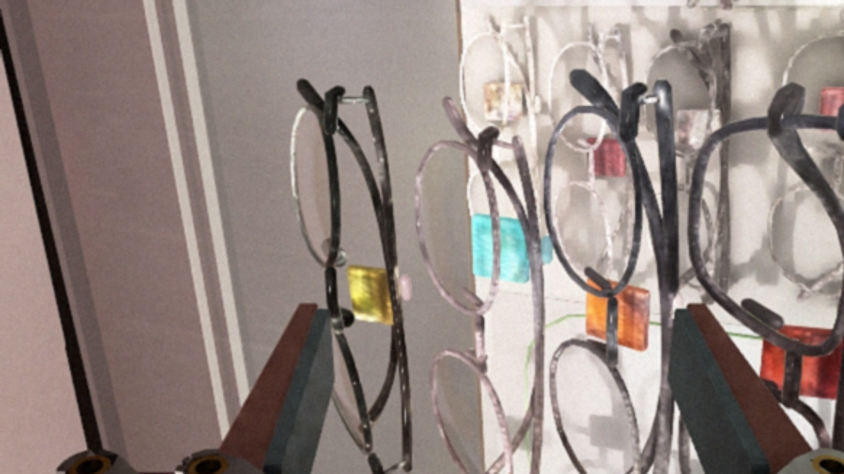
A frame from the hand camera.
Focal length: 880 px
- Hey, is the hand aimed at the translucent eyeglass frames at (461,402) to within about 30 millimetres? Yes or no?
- No
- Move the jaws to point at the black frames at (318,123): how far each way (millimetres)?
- Adjust 56 millimetres left and 27 millimetres up.
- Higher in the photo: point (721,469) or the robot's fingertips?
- In the photo, the robot's fingertips appear higher than point (721,469).
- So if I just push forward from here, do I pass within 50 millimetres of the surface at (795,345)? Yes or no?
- No
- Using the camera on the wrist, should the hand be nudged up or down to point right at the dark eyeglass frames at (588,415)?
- Down.
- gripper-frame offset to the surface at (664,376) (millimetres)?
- The surface at (664,376) is 55 millimetres right, 44 millimetres down and 46 millimetres forward.
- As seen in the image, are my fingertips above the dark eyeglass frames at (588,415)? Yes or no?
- Yes.
